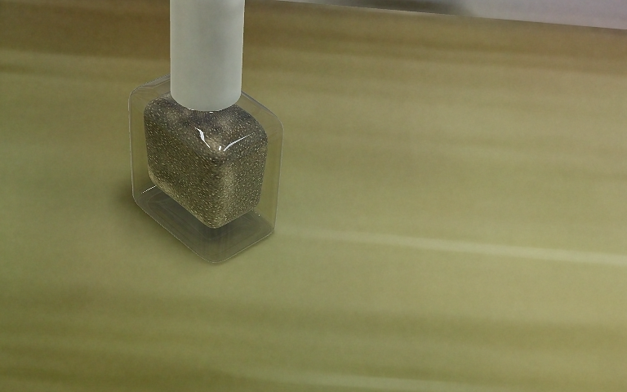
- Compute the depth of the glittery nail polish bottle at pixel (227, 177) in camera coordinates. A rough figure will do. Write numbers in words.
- twenty-one centimetres
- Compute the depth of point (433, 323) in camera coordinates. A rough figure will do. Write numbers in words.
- twenty-two centimetres
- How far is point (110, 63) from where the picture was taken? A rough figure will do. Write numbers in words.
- twenty-nine centimetres
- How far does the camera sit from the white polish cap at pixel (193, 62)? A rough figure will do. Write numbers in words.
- twenty centimetres
